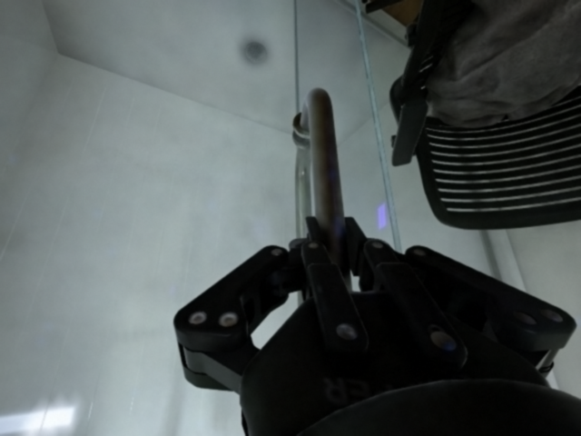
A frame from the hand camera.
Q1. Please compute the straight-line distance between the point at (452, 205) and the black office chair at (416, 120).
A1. 0.275 m

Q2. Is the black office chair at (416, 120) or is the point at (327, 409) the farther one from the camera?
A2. the black office chair at (416, 120)

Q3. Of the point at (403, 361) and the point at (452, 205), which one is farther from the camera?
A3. the point at (452, 205)

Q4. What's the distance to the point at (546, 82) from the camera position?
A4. 0.530 m

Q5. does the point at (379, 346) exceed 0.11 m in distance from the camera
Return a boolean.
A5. false

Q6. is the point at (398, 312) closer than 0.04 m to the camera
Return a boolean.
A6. false

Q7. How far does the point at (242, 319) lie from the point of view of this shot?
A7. 0.082 m

